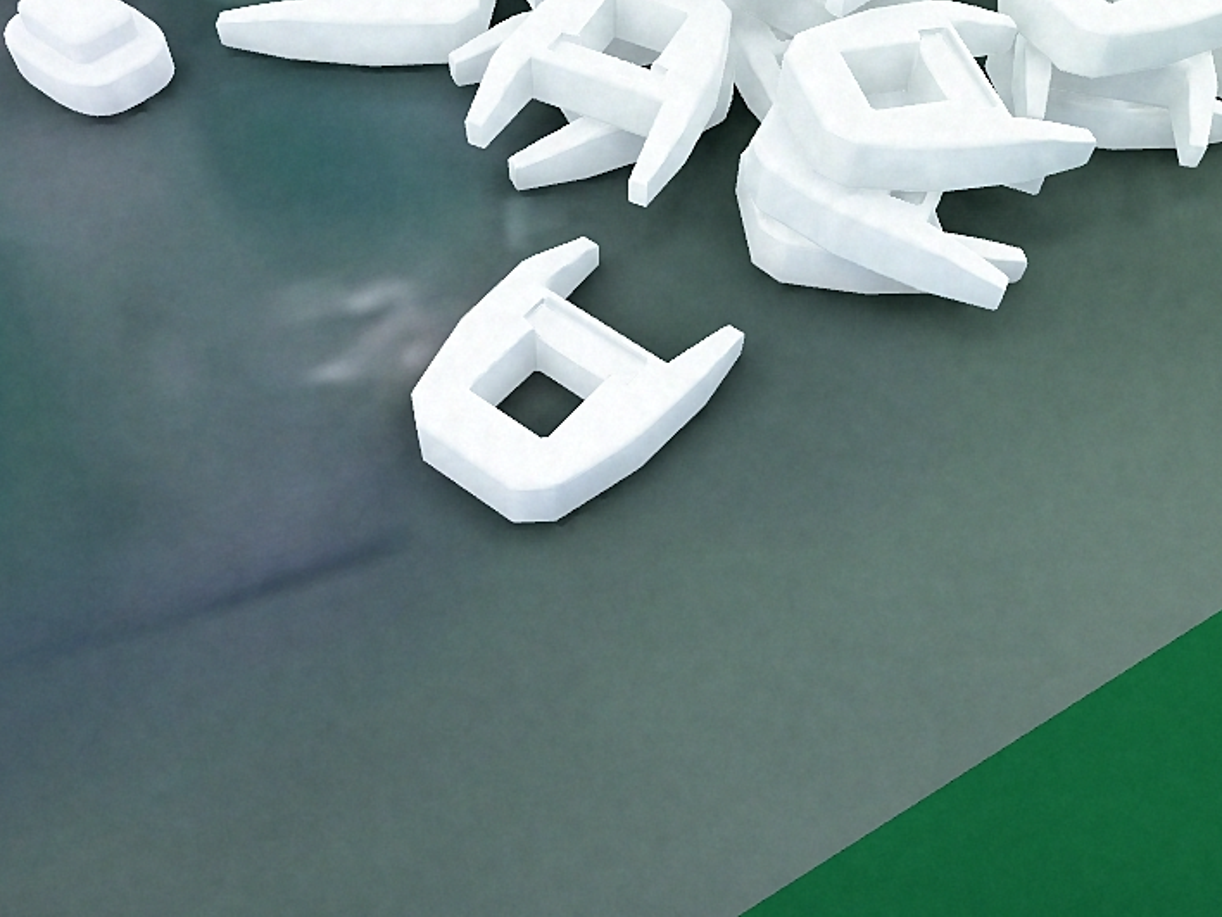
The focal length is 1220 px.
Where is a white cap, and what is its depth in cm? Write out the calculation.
Position in the image: (87, 75)
Endpoints: (59, 103), (118, 0)
Size in pixels = sqrt((118 - 59)**2 + (103 - 0)**2) = 119 px
Physical size ~ 1.3 cm
Depth = focal length * physical size / size in pixels = 1220 * 1.3 / 119 = 13.3 cm
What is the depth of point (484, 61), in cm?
14.5
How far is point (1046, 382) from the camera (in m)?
0.131
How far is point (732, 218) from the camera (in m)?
0.140
